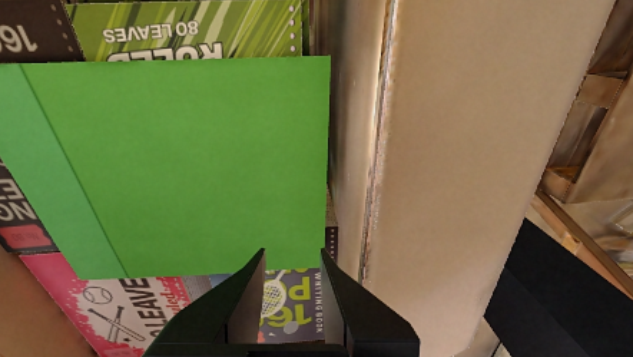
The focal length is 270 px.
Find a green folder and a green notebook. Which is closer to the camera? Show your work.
Green folder: pixel (135, 210), depth ≈ 24.4 cm
Green notebook: pixel (153, 30), depth ≈ 17.7 cm
Comparison: 17.7 < 24.4
Closer: green notebook
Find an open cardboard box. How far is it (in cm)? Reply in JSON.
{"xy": [437, 237], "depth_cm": 21.9}
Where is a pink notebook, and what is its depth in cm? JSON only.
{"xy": [123, 304], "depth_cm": 31.5}
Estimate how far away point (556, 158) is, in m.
0.984
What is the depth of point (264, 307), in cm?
33.9
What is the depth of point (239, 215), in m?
0.254
